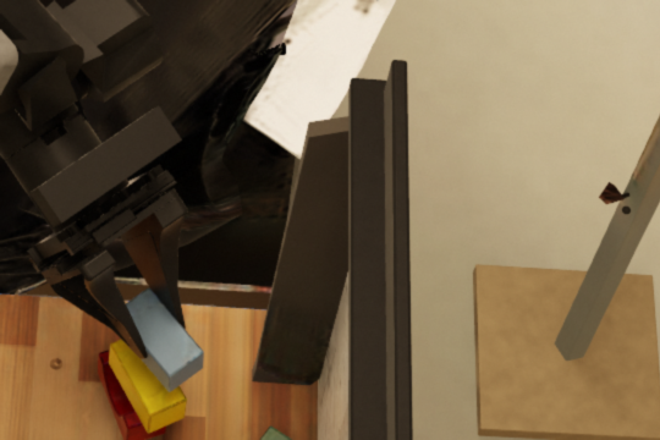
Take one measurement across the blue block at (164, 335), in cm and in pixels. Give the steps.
True span ≈ 2.8 cm
Edge pixels: (146, 350), (179, 323)
Span in the image = sqrt((179 - 146)^2 + (350 - 323)^2) = 43 px
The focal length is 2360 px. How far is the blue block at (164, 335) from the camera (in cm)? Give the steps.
Distance from the camera = focal length * true span / span in the image = 2360 * 2.8 / 43 = 153.7 cm
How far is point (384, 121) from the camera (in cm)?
134.6
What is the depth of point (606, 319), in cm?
232.8
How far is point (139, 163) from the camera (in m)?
1.415
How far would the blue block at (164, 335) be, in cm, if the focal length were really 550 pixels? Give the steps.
Distance from the camera = focal length * true span / span in the image = 550 * 2.8 / 43 = 35.8 cm
